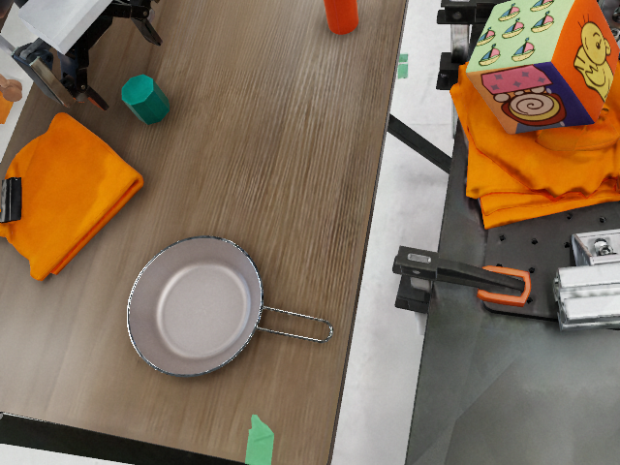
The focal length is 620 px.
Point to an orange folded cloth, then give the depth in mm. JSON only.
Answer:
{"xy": [87, 186], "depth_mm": 666}

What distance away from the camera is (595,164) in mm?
494

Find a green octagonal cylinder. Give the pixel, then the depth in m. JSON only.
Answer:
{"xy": [139, 89], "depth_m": 0.673}

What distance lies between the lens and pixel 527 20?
0.47 meters

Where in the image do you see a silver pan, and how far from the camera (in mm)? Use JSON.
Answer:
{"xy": [198, 278], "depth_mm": 614}

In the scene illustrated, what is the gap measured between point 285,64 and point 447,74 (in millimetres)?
178

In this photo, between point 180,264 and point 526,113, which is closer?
point 526,113

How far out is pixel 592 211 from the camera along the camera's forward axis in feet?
1.66

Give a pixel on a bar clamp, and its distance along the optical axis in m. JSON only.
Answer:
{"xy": [421, 265], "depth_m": 0.485}

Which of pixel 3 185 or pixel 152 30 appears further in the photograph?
pixel 3 185

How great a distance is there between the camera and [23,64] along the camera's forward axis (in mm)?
543

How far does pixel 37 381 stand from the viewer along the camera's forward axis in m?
0.61

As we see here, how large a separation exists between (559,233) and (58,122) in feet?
1.79

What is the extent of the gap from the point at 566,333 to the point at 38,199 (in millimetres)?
546

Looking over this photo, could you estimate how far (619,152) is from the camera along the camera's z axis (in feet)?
1.63

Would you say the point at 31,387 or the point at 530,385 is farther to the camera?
the point at 31,387

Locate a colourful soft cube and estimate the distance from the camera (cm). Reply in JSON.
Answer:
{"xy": [575, 65], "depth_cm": 45.4}

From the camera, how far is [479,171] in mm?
535

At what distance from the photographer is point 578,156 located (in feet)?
1.65

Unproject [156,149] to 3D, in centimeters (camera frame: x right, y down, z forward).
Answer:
(-17.1, -9.2, 68.9)

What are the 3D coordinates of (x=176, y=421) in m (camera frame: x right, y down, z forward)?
(-0.122, 0.173, 0.564)

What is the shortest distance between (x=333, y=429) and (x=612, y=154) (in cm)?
32.3
